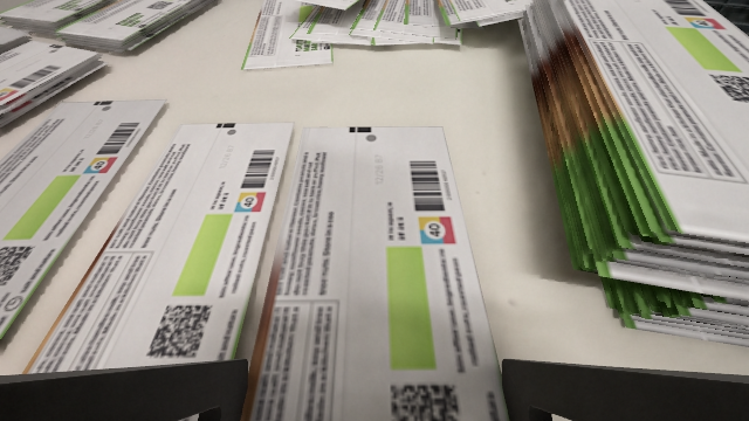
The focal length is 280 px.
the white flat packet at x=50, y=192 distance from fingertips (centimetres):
20.4
